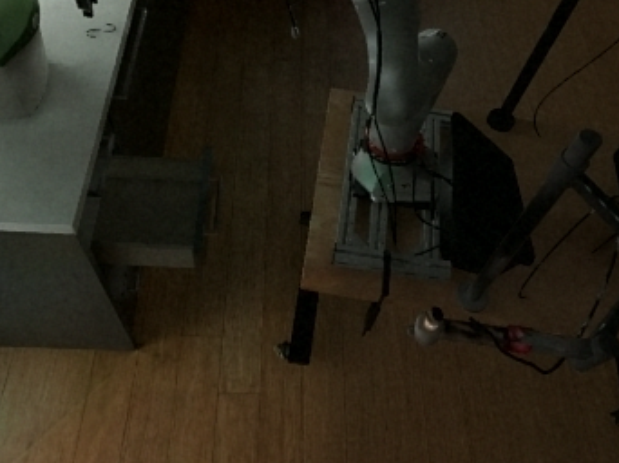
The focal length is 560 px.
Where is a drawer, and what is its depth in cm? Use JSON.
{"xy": [167, 226], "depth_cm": 147.1}
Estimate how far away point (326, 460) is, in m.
1.74
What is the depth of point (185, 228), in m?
1.47
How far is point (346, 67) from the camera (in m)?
2.69
